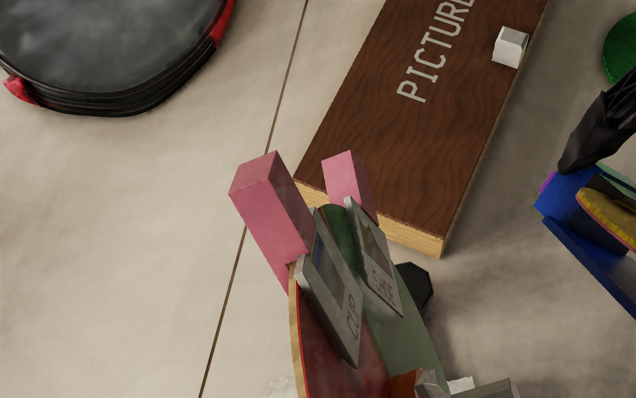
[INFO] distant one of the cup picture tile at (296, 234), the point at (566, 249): The point at (566, 249).
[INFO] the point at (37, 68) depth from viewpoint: 58.7 cm.
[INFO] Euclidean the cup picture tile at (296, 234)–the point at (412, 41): 30.3 cm.
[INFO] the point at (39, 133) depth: 58.8 cm.
